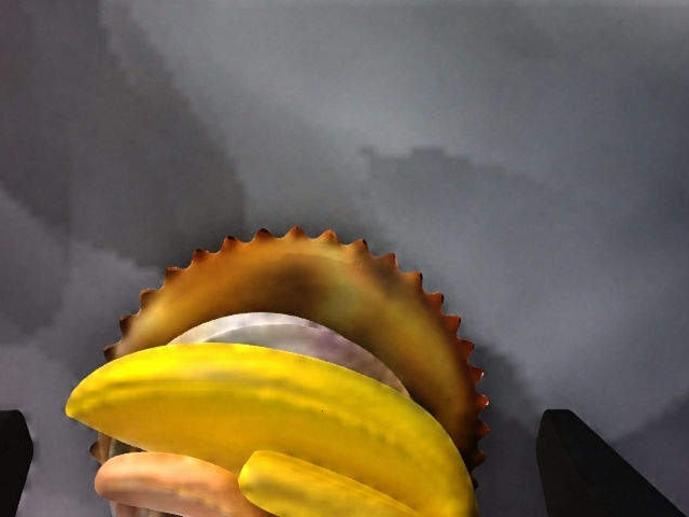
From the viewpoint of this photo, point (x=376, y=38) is 0.138 m away.
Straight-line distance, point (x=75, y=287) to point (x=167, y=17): 0.061 m.
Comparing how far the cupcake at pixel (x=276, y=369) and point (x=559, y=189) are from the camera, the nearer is the cupcake at pixel (x=276, y=369).
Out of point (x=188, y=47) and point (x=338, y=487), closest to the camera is point (x=338, y=487).
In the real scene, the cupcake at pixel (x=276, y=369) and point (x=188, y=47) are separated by 0.087 m, point to point.
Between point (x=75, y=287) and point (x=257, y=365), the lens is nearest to point (x=257, y=365).
